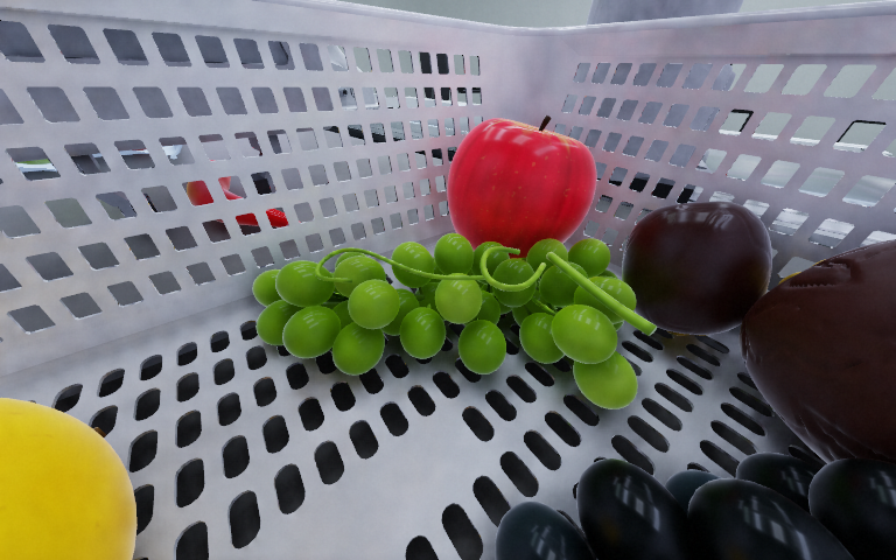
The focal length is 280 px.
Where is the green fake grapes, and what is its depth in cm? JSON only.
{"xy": [337, 315], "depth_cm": 9.6}
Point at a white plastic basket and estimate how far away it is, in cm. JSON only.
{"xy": [391, 480], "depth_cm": 6.9}
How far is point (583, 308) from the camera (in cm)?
7.8
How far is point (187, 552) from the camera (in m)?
0.064
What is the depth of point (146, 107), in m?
0.146
